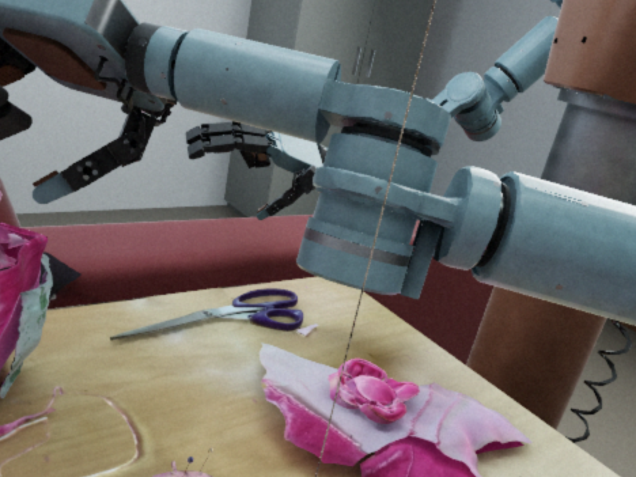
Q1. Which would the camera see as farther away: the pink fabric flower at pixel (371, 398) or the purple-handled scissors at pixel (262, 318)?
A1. Probably the purple-handled scissors.

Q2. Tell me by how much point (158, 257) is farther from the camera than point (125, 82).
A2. Point (158, 257) sits 0.597 meters further back.

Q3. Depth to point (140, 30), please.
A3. 0.304 meters or so.

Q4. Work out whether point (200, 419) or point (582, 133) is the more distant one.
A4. Point (582, 133) sits farther back.

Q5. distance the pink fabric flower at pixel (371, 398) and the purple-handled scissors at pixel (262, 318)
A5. Somewhere around 0.181 meters.

